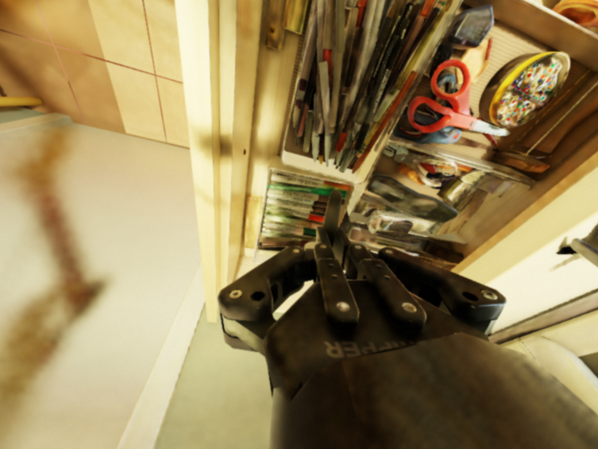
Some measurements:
The picture puts point 47,31 at a depth of 0.73 metres.
The picture puts the red handled scissors seen at 468,122 at a depth of 0.28 metres.
The picture puts point 556,331 at a depth of 0.29 metres.
The picture puts point 285,7 at a depth of 0.21 metres.
The picture puts point 558,68 at a depth of 0.25 metres.
The picture puts point 383,406 at a depth of 0.03 metres.
